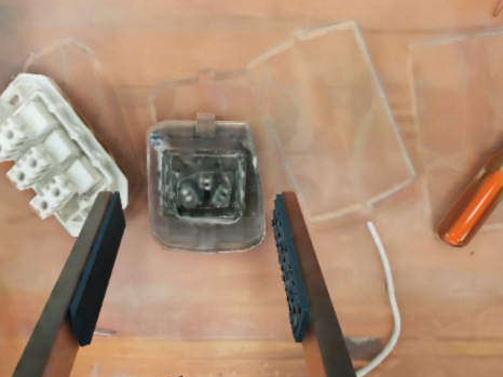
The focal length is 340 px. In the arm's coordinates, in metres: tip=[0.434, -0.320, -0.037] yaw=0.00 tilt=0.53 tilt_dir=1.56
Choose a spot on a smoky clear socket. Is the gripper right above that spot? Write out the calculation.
Smoky clear socket: at (228, 197)
Where the gripper would land: (200, 191)
Gap right in the image ≈ 0.015 m
Gap up in the image ≈ -0.003 m
Image right, in the arm's axes = (cos(yaw), sin(yaw)) = (cos(0.00), sin(0.00)) = (1.000, 0.000)
Image up, in the arm's axes = (-sin(yaw), cos(yaw)) = (0.000, 1.000)
Move = gap right × image right + gap up × image up = 0.015 × (1.000, 0.000) + (-0.003) × (0.000, 1.000) = (0.015, -0.003) m
New position = tip + move = (0.434, -0.320) + (0.015, -0.003) = (0.449, -0.323) m
Distance to move = √(0.015² + (-0.003)²) = 0.015 m
Lined up (within 0.02 m)? 0.015 < 0.02, so yes
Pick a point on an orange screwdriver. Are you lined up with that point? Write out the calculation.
Orange screwdriver: at (457, 226)
Where the gripper would land: (200, 191)
Gap right in the image ≈ 0.155 m
Gap up in the image ≈ -0.023 m
Image right, in the arm's axes = (cos(yaw), sin(yaw)) = (cos(0.00), sin(0.00)) = (1.000, 0.000)
Image up, in the arm's axes = (-sin(yaw), cos(yaw)) = (0.000, 1.000)
Move = gap right × image right + gap up × image up = 0.155 × (1.000, 0.000) + (-0.023) × (0.000, 1.000) = (0.155, -0.023) m
New position = tip + move = (0.434, -0.320) + (0.155, -0.023) = (0.589, -0.343) m
Distance to move = √(0.155² + (-0.023)²) = 0.157 m
Lined up (within 0.02 m)? 0.157 ≥ 0.02, so no
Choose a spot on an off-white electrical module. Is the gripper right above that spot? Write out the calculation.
Off-white electrical module: at (35, 116)
Where the gripper would land: (200, 191)
Gap right in the image ≈ -0.094 m
Gap up in the image ≈ 0.042 m
Image right, in the arm's axes = (cos(yaw), sin(yaw)) = (cos(0.00), sin(0.00)) = (1.000, 0.000)
Image up, in the arm's axes = (-sin(yaw), cos(yaw)) = (0.000, 1.000)
Move = gap right × image right + gap up × image up = -0.094 × (1.000, 0.000) + 0.042 × (0.000, 1.000) = (-0.094, 0.042) m
New position = tip + move = (0.434, -0.320) + (-0.094, 0.042) = (0.340, -0.278) m
Distance to move = √((-0.094)² + 0.042²) = 0.103 m
Lined up (within 0.02 m)? 0.103 ≥ 0.02, so no
